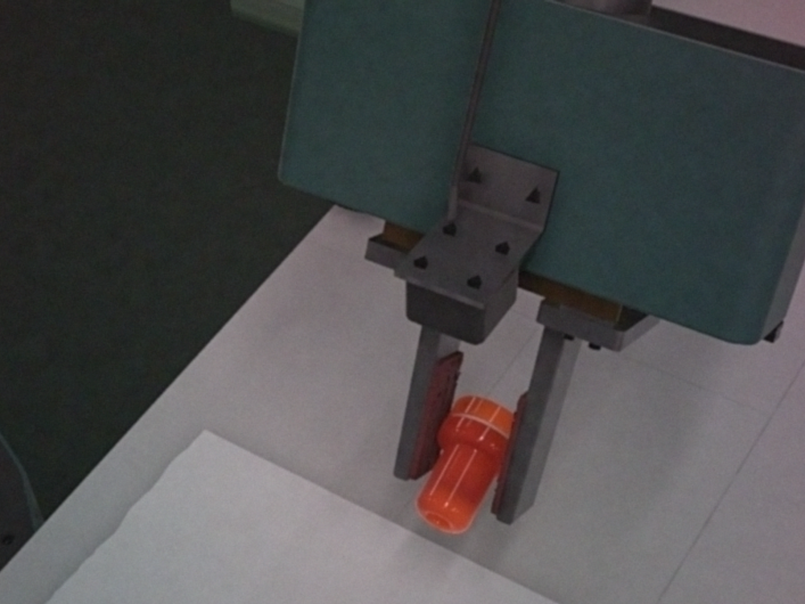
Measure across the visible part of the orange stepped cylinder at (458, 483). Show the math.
Real size ~ 3.6 cm
Edges: (443, 530), (480, 418)
Apparent size = sqrt((480 - 443)**2 + (530 - 418)**2) = 118 px
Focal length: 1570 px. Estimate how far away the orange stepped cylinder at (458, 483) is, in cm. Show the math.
Distance = focal length * real size / apparent size = 1570 * 3.6 / 118 = 47.9 cm
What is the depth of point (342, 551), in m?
0.53
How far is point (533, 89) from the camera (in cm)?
42.2
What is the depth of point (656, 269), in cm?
41.8
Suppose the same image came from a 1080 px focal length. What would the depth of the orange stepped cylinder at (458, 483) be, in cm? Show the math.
Distance = focal length * real size / apparent size = 1080 * 3.6 / 118 = 32.9 cm
